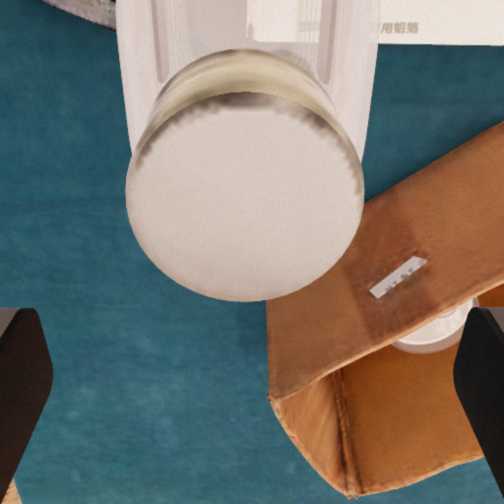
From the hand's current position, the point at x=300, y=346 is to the right.
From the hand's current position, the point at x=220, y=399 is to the left.
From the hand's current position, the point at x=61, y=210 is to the left.
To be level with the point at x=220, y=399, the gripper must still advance 28 centimeters.
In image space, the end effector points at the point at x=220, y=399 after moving down.
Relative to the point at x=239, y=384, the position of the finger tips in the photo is higher.
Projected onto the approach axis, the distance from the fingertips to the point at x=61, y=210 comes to 28 centimeters.
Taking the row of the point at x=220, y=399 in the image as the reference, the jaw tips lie above it.
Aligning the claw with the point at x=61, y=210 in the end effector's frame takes 15 centimeters left and 11 centimeters down.
